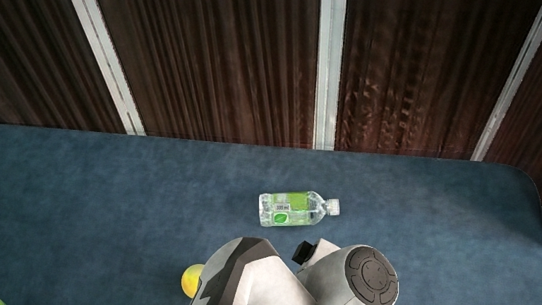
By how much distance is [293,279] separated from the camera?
565 mm

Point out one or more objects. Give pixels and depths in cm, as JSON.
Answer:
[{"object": "clear plastic bottle", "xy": [282, 209], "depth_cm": 102.0}]

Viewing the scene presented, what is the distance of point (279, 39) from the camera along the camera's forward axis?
1.121m

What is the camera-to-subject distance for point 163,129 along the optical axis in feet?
4.685

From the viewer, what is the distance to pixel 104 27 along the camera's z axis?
3.741 ft

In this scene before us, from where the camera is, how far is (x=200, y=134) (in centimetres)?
142.7

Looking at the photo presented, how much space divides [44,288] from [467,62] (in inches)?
42.19

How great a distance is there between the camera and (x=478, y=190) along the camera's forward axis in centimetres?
109.2

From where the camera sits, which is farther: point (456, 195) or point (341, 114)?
point (341, 114)

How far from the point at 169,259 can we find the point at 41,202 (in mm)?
329

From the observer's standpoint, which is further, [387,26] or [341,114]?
[341,114]

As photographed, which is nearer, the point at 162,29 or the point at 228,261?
the point at 228,261

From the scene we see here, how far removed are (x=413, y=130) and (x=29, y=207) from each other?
98.5 cm

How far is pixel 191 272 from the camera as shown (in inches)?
37.34

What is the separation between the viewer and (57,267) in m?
1.035

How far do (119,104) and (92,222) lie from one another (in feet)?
1.175

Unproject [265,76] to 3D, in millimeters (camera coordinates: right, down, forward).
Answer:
(-12, -178, 1217)

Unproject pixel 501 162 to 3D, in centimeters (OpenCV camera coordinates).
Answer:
(65.0, 2.9, 146.2)
